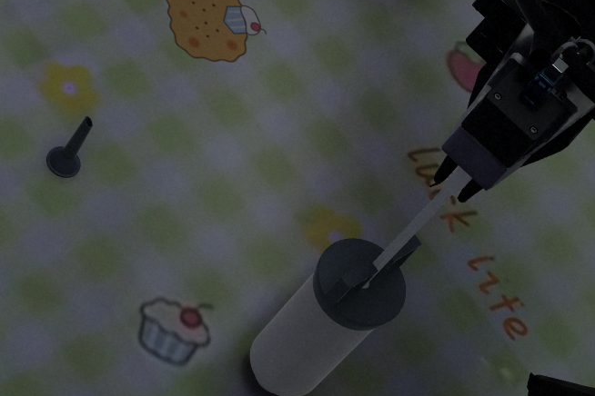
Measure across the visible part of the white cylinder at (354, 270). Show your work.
Physical size ≈ 5.2 cm
Endpoints: (329, 245), (398, 314)
Size in the image = √((398 - 329)² + (314 - 245)²) = 98 px
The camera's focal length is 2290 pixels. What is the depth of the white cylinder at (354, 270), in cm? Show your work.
Distance = focal length · physical size / size in the image = 2290 · 5.2 / 98 = 121.5 cm
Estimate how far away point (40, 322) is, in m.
1.267
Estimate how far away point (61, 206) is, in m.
1.311
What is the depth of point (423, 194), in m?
1.429
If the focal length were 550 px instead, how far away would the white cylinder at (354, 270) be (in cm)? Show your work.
Distance = focal length · physical size / size in the image = 550 · 5.2 / 98 = 29.2 cm
